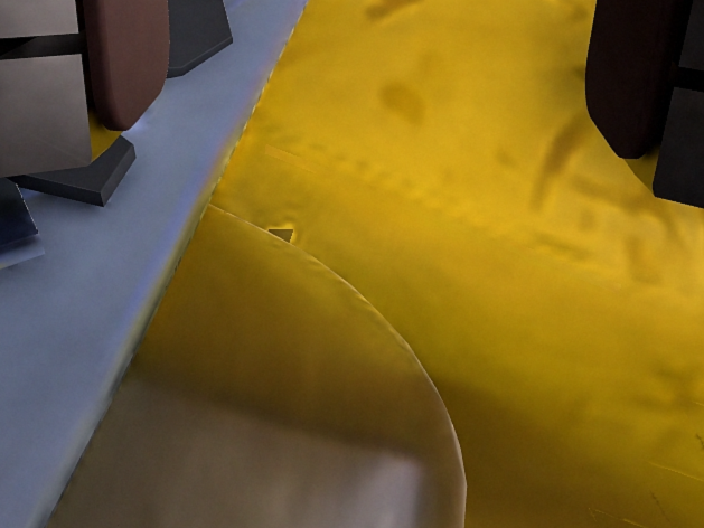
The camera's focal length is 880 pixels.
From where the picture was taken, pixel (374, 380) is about 7.6 inches away.
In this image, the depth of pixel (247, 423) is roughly 7.0 inches.
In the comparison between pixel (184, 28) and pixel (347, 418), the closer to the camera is pixel (347, 418).
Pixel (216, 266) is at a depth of 7.9 inches.
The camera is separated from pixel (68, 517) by 6.4 inches.
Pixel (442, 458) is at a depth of 8.0 inches.
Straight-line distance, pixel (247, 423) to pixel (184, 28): 4.2 inches.
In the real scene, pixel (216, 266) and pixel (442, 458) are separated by 2.7 inches, point to point.
